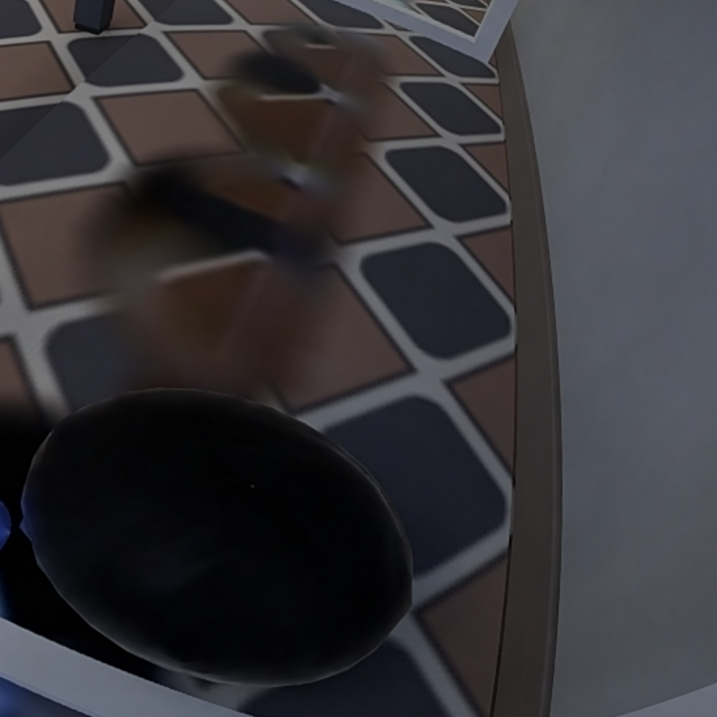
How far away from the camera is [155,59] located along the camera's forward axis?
0.774 m

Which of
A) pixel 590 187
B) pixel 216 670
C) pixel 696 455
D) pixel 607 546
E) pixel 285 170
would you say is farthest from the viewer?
pixel 285 170

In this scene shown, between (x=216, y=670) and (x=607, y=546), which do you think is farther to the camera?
(x=607, y=546)

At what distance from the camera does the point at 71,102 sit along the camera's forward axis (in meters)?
0.660

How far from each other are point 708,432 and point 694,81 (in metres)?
0.306

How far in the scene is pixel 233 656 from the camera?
0.316 meters

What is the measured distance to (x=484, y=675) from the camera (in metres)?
0.449

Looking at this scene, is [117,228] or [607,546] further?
[117,228]

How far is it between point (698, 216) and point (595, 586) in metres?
0.266

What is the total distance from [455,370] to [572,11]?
61.1cm

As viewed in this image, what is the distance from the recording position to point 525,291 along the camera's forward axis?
27.96 inches

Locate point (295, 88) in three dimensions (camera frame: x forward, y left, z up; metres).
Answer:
(0.844, 0.079, 0.367)

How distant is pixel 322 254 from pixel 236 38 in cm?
45.5

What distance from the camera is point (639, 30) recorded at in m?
0.611

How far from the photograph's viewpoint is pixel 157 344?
0.513 metres

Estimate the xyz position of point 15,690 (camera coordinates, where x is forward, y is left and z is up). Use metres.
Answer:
(0.323, 0.194, -0.204)

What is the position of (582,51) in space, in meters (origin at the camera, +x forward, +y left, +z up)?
(0.772, -0.308, 0.389)

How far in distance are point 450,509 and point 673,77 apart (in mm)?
424

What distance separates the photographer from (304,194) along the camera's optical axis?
27.65 inches

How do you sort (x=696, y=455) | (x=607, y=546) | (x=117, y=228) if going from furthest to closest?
1. (x=117, y=228)
2. (x=607, y=546)
3. (x=696, y=455)

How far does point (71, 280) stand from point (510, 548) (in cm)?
43.2

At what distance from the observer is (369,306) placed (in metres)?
0.632
